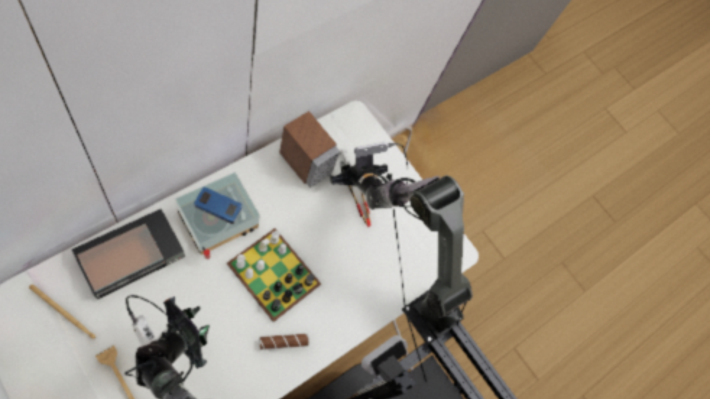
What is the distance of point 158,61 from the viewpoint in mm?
1110

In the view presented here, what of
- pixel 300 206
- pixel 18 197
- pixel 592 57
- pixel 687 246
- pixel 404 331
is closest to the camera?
pixel 18 197

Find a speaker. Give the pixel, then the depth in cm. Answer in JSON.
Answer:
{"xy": [302, 148], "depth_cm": 154.1}

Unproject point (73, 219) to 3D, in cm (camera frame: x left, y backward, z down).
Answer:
(67.4, -140.0, 4.7)

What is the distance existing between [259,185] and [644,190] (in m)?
1.988

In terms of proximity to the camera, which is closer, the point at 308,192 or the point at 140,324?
the point at 140,324

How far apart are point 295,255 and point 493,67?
66.16 inches

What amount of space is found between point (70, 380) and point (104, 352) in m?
0.101

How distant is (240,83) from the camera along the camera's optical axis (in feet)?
4.489

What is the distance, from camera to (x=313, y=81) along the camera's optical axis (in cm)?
160.1

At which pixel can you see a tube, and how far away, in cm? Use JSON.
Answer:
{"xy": [287, 340], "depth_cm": 146.2}

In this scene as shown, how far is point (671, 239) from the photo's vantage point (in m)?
2.747

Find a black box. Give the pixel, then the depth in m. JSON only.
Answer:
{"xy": [113, 272], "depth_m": 1.426}

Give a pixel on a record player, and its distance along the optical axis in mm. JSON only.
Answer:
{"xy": [206, 229], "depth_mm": 1468}

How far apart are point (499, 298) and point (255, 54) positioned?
1.594 meters

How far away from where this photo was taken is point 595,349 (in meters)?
2.465

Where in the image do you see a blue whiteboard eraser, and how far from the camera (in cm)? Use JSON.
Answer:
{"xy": [219, 203], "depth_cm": 147.3}

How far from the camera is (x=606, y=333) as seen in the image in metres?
2.503

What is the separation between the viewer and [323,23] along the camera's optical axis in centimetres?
138.0

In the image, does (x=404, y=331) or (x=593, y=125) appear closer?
(x=404, y=331)

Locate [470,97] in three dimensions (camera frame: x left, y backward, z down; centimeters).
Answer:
(-54.0, -283.9, -47.7)

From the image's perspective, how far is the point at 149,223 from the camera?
4.880 ft
